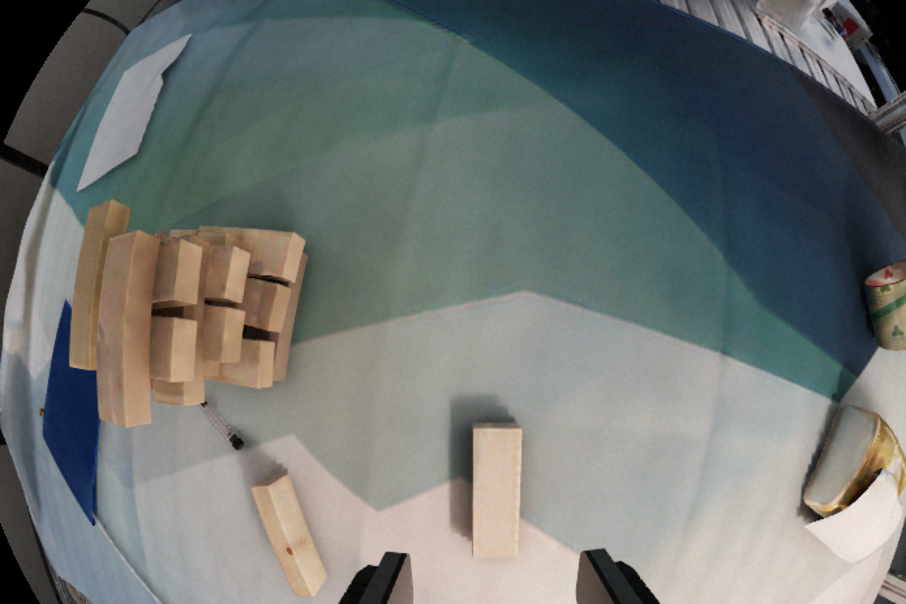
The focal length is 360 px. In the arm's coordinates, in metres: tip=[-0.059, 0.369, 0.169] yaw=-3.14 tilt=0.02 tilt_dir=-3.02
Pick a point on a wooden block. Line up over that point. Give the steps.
Wooden block: at (490, 539)
Spot straight below the gripper: (486, 490)
Error right in the picture: about 0.002 m
Error up in the picture: about -0.029 m
Picture right, in the arm's axes = (cos(yaw), sin(yaw)) = (cos(-3.14), sin(-3.14)) = (-1.000, -0.002)
Picture up, in the arm's axes = (-sin(yaw), cos(yaw)) = (0.002, -1.000)
Move = error right * picture right + error up * picture up = 0.002 * (-1.000, -0.002) + (-0.029) * (0.002, -1.000) = (-0.002, 0.029) m
Goal = tip + move = (-0.059, 0.369) + (-0.002, 0.029) = (-0.061, 0.398) m
Length of the move = sqrt((-0.002)^2 + 0.029^2) = 0.029 m
Already lined up (within 0.02 m)? 0.029 >= 0.02, so no
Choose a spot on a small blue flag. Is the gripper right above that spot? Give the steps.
Small blue flag: at (86, 395)
Spot straight below the gripper: (486, 490)
Error right in the picture: about -0.367 m
Error up in the picture: about 0.024 m
Picture right, in the arm's axes = (cos(yaw), sin(yaw)) = (cos(-3.14), sin(-3.14)) = (-1.000, -0.002)
Picture up, in the arm's axes = (-sin(yaw), cos(yaw)) = (0.002, -1.000)
Move = error right * picture right + error up * picture up = -0.367 * (-1.000, -0.002) + 0.024 * (0.002, -1.000) = (0.367, -0.023) m
Goal = tip + move = (-0.059, 0.369) + (0.367, -0.023) = (0.308, 0.346) m
Length of the move = sqrt(0.367^2 + (-0.023)^2) = 0.368 m
Lined up (within 0.02 m)? 0.368 >= 0.02, so no
